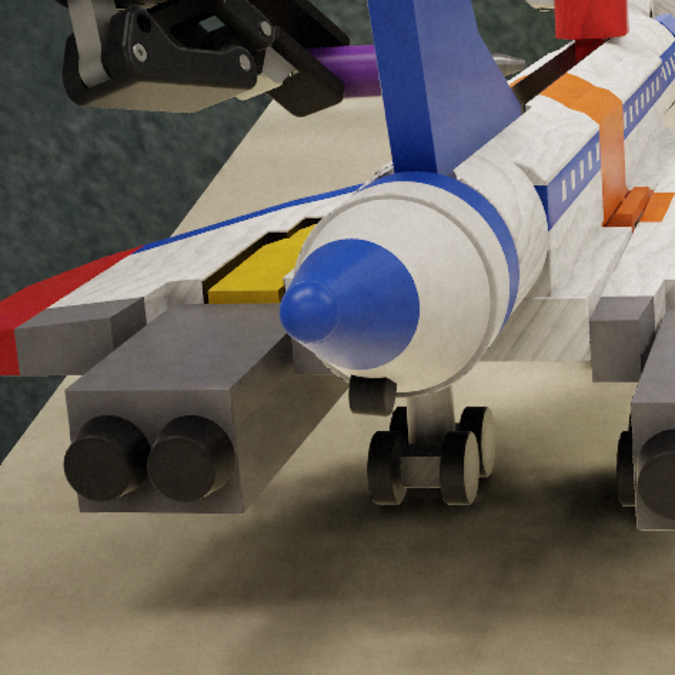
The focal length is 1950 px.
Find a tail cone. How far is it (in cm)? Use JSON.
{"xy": [377, 278], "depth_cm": 29.2}
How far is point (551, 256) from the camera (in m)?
0.379
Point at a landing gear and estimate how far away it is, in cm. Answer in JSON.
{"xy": [423, 448], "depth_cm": 48.1}
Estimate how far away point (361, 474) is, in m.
0.507
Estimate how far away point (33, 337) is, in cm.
40.0
